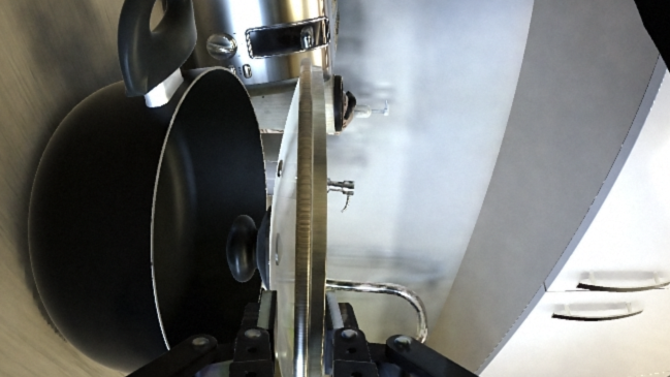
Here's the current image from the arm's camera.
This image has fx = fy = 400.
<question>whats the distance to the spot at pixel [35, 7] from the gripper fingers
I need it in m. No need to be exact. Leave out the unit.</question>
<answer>0.25</answer>
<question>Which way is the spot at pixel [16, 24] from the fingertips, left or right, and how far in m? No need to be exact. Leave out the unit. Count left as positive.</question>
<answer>0.18</answer>
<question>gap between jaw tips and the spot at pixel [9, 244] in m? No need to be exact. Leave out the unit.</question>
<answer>0.18</answer>
